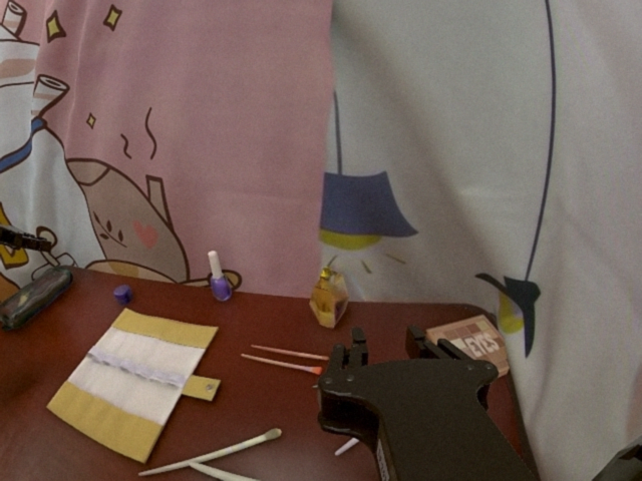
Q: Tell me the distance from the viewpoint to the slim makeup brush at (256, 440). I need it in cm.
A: Approximately 24.1cm.
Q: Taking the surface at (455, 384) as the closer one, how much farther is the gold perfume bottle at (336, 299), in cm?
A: Approximately 27.3cm.
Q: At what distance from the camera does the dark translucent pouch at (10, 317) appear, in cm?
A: Approximately 32.7cm.
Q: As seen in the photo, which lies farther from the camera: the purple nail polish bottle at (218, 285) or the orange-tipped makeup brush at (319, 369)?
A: The purple nail polish bottle.
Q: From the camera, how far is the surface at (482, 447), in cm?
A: Approximately 7.0cm.
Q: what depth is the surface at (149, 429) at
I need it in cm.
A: Approximately 23.3cm.
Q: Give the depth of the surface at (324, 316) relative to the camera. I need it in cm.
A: Approximately 39.6cm.
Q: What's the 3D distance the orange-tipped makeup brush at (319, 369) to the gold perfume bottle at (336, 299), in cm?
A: Approximately 9.6cm.
